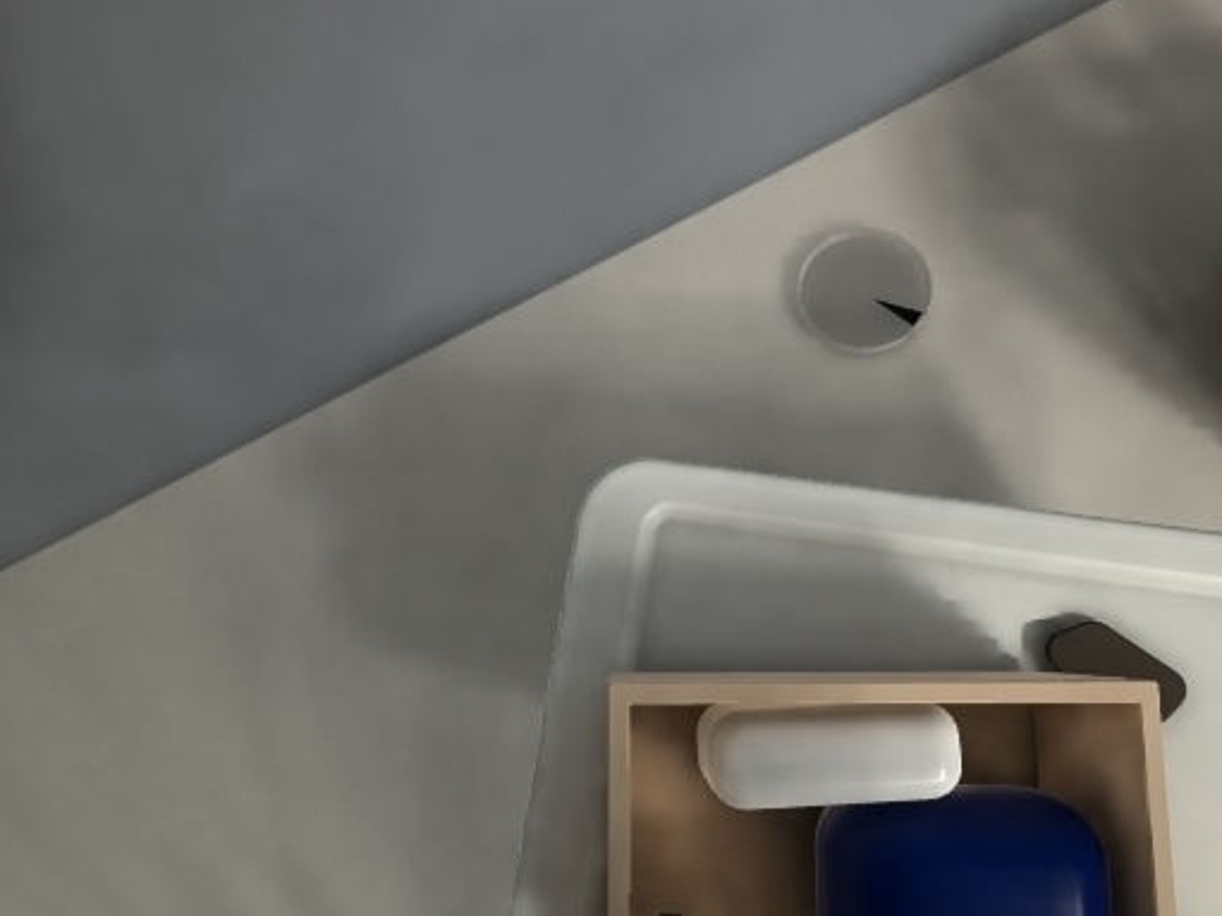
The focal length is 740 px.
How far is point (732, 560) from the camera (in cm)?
29.3
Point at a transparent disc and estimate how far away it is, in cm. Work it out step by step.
Position in the image: (862, 269)
Endpoints: (796, 290), (932, 290)
Apparent size = 932 - 796 = 136 px
Physical size ≈ 7.5 cm
Distance = focal length × physical size / apparent size = 740 × 7.5 / 136 = 40.8 cm
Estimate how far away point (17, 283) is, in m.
0.281
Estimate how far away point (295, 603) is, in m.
0.426
